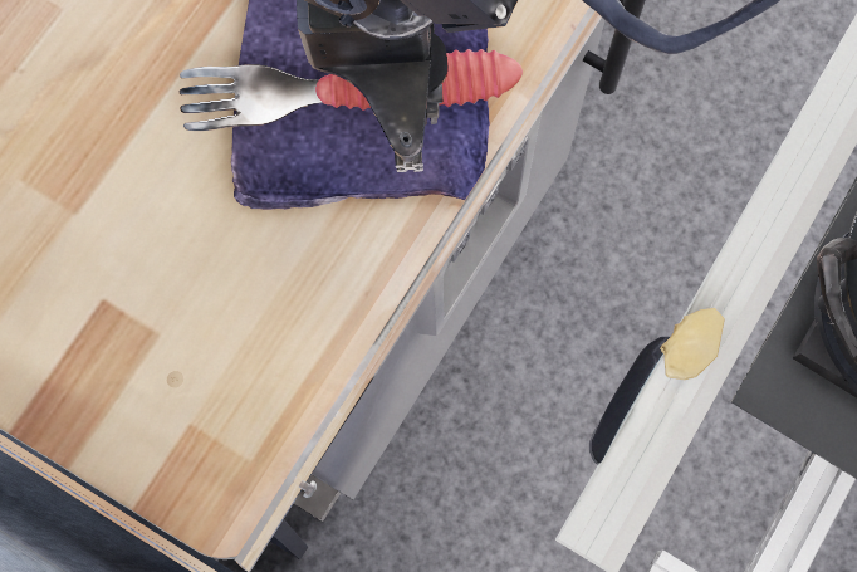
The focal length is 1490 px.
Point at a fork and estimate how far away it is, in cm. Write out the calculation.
Pixel: (269, 86)
Endpoints: (272, 68), (275, 120)
Size in pixels = √((275 − 272)² + (120 − 68)²) = 52 px
Real size ≈ 2.2 cm
Depth = focal length × real size / size in pixels = 1490 × 2.2 / 52 = 63.0 cm
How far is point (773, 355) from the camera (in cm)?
63.9
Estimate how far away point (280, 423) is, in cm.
62.1
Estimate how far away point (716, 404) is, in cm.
123.9
